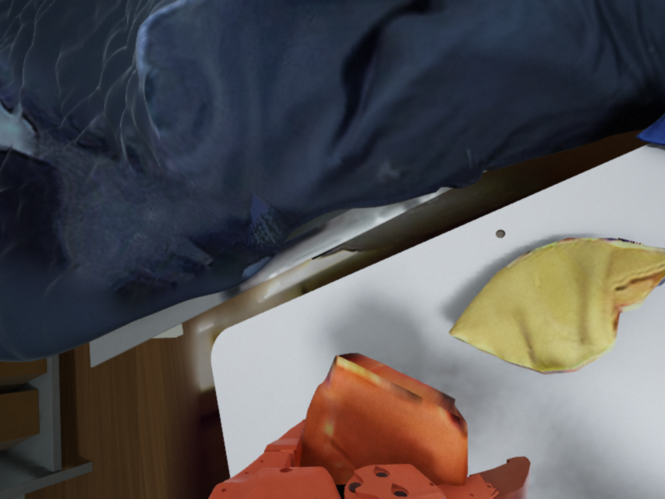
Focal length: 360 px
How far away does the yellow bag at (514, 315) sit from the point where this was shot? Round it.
about 22 centimetres

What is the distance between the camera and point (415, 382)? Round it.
about 17 centimetres

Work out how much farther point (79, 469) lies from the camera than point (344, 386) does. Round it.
about 107 centimetres

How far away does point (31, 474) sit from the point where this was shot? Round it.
about 122 centimetres

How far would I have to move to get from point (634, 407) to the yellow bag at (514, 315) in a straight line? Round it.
about 11 centimetres

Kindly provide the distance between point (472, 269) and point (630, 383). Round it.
about 13 centimetres

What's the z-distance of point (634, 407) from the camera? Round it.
about 23 centimetres

